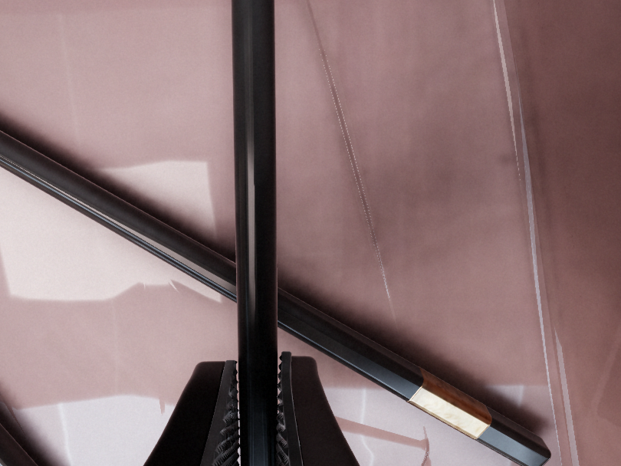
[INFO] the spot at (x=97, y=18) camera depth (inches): 3.9
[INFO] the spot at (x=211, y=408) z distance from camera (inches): 2.9
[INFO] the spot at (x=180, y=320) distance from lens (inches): 4.7
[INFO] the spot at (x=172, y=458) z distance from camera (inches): 2.5
